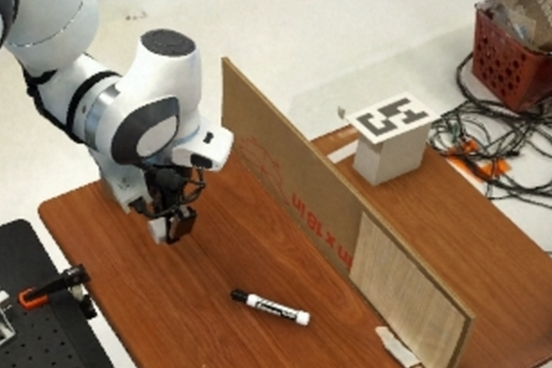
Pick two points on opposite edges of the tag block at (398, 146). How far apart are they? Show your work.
Actual size ≈ 14.0 cm
Opposite edges: (385, 100), (406, 172)
Apparent size = √((406 − 385)² + (172 − 100)²) = 75 px
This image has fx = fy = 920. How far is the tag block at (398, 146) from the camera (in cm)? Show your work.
Distance from the camera = focal length × actual size / apparent size = 920 × 14.0 / 75 = 171.7 cm
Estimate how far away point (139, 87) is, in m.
1.118
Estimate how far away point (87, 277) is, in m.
1.409
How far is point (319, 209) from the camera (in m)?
1.417
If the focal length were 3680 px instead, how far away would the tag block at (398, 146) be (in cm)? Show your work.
Distance from the camera = focal length × actual size / apparent size = 3680 × 14.0 / 75 = 686.9 cm
